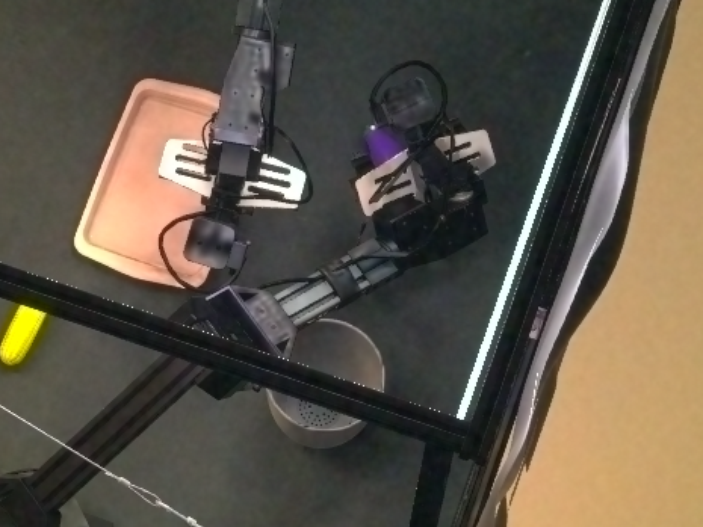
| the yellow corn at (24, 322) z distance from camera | 4.4 m |
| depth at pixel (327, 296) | 4.2 m |
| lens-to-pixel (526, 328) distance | 3.1 m |
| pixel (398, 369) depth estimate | 4.5 m |
